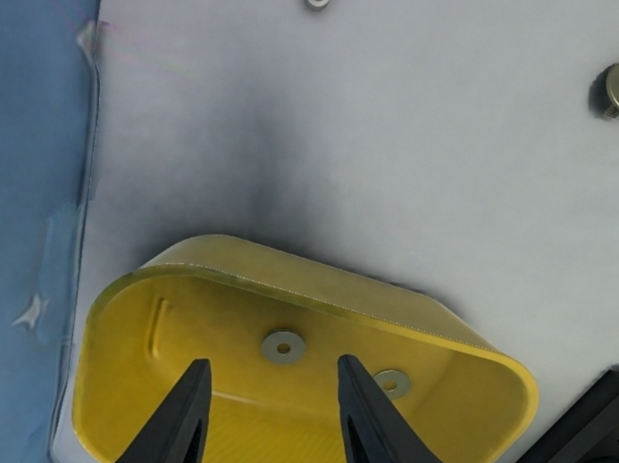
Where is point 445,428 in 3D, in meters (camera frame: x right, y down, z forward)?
(0.088, 0.134, 0.227)

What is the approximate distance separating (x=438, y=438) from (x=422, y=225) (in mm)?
156

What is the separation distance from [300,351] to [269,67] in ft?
0.627

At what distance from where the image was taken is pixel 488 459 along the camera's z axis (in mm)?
201

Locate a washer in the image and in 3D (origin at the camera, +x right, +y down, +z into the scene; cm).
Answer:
[614, 87], at (15.0, -7.5, 15.9)

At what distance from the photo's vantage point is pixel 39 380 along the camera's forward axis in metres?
0.186

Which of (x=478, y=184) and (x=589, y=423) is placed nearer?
(x=478, y=184)

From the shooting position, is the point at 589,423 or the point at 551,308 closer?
the point at 551,308

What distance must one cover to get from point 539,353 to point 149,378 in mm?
300

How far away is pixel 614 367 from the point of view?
27.2cm

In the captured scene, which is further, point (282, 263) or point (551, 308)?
point (551, 308)

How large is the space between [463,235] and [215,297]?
0.170 m

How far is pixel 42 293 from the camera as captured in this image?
156 millimetres

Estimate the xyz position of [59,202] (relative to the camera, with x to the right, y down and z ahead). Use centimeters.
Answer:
(-14.3, -1.7, 13.7)

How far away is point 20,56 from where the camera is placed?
0.290 feet

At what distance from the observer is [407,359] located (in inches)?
9.41

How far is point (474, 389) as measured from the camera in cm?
21.4

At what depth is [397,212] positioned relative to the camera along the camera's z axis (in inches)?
7.33
